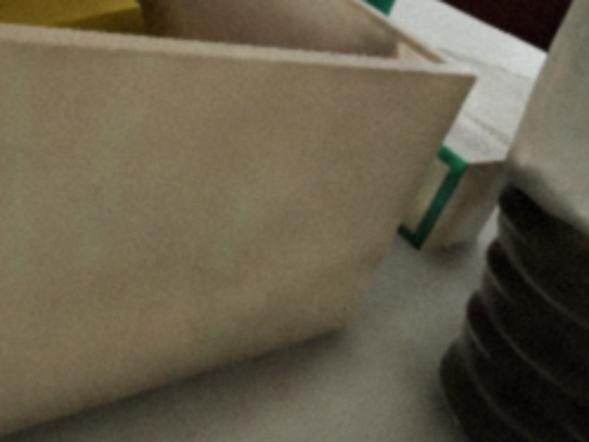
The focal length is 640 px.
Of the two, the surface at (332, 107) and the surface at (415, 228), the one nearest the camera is the surface at (332, 107).
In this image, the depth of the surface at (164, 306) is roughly 3.8 in.
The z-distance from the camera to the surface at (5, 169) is 2.6 in.
